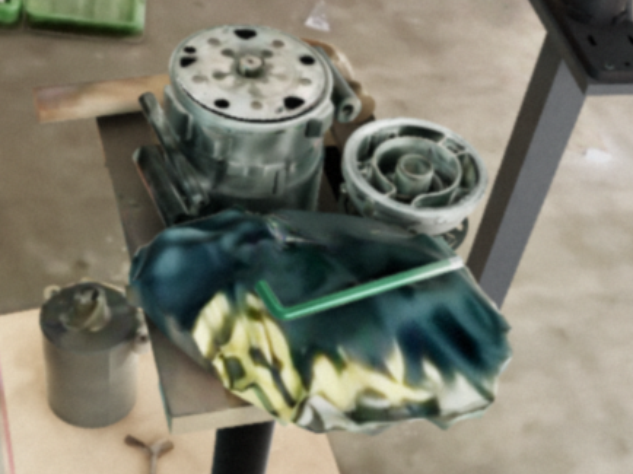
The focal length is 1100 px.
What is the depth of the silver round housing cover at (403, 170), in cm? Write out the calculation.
Actual size ≈ 10.8 cm
Edges: (343, 150), (482, 198)
Apparent size = sqrt((482 - 343)^2 + (198 - 150)^2) = 147 px
Depth = focal length * actual size / apparent size = 1100 * 10.8 / 147 = 80.8 cm
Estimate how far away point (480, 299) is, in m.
0.730
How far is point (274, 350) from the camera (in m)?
0.691
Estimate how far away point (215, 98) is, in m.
0.692
